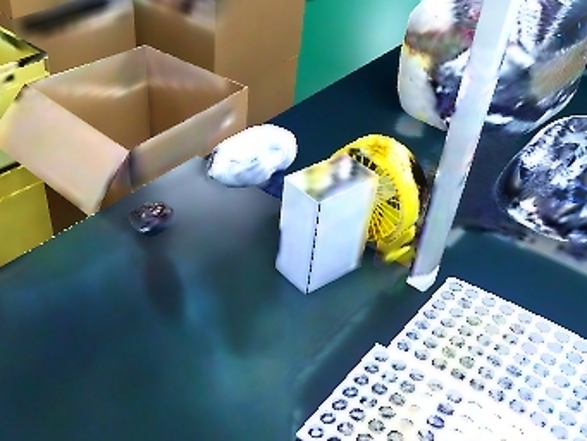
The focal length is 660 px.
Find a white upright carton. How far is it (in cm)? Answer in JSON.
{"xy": [334, 217], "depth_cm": 137.2}
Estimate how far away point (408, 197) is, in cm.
142.3
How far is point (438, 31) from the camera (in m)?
1.920
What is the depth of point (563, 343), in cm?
123.3
